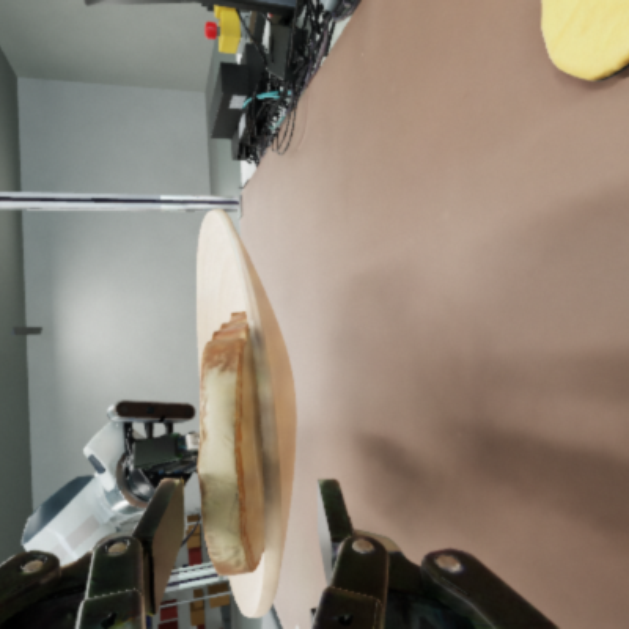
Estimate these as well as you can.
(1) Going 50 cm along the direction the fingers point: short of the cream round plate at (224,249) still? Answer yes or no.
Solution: no
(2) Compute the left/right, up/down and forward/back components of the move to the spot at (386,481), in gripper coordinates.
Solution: Shift 15.0 cm right, 16.4 cm down and 37.2 cm forward.
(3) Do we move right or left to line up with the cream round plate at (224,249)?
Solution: Left, judging by the image.
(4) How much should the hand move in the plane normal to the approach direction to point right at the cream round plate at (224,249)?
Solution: Move 3.5 cm left and 11.4 cm up.
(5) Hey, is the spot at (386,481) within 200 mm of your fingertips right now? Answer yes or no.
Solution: no
